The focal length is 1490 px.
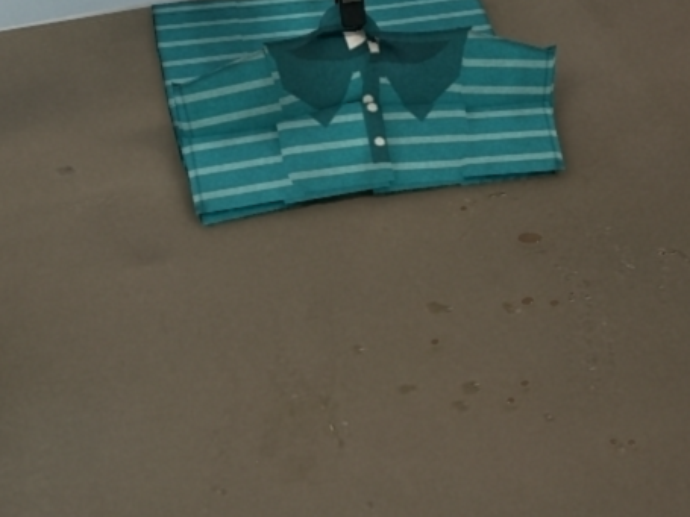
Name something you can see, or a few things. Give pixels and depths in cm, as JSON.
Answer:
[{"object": "polo shirt", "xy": [294, 117], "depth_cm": 131.7}]

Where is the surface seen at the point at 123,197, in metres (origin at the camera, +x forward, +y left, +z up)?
(1.299, 0.187, 0.053)

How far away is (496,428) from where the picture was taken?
1135 millimetres

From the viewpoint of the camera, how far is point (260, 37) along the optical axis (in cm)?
143.3

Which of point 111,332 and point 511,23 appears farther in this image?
point 511,23

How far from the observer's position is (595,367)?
1.172m

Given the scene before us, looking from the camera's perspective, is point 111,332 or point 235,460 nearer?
point 235,460

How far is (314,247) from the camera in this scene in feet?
4.131

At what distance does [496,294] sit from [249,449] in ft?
0.799

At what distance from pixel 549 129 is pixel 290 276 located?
0.915ft

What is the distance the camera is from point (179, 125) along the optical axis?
1.310m

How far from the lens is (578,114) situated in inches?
53.87

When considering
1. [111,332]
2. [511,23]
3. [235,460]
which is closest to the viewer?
[235,460]

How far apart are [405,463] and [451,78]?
38.3cm

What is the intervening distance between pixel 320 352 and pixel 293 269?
9.0 centimetres

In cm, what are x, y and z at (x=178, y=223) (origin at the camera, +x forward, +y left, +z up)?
(127.8, 13.9, 3.0)

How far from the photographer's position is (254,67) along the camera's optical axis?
1.289 meters

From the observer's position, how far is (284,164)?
1297 mm
